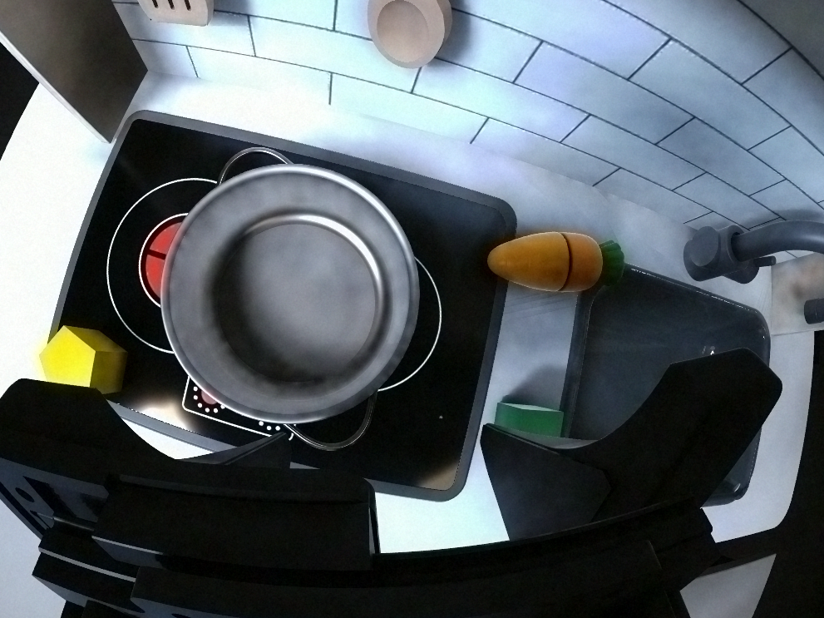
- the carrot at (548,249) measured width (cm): 3.1
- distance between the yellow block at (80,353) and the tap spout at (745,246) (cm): 42.2
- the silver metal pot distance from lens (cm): 23.3
